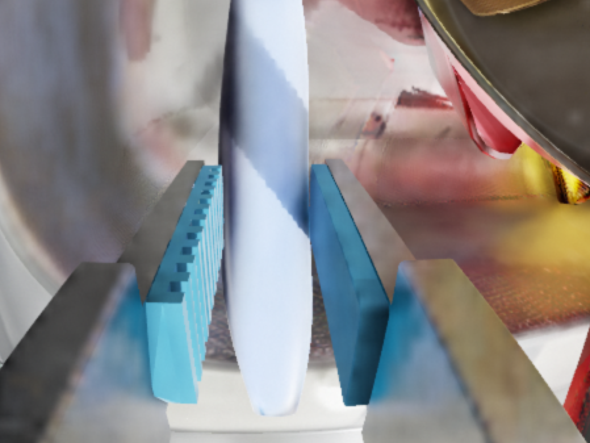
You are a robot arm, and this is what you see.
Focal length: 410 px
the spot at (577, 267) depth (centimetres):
17
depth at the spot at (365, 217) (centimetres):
6
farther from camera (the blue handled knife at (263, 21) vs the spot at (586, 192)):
spot at (586, 192)
